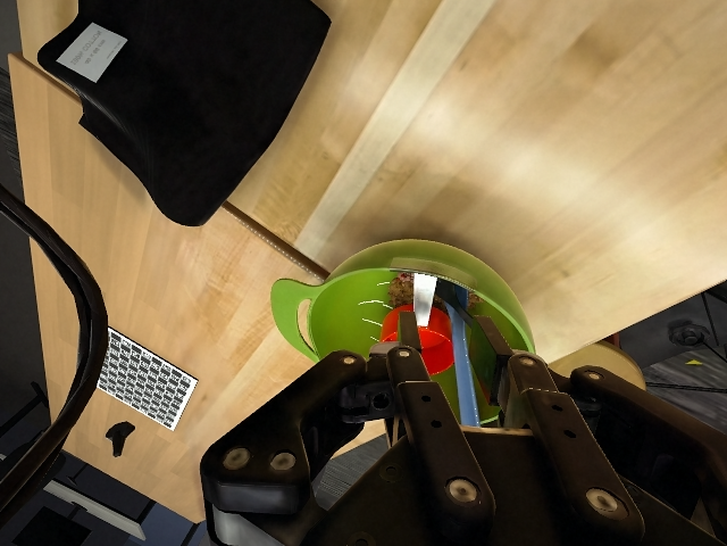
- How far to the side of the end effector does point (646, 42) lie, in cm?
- 12.2 cm right
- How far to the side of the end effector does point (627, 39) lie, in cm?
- 11.2 cm right
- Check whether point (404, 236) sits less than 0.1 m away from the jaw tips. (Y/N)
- N
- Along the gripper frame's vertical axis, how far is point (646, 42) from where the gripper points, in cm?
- 14.2 cm up
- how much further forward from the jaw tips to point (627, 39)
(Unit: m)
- 0.093 m
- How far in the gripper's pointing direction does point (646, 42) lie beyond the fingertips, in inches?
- 3.6 in
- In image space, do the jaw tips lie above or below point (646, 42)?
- below
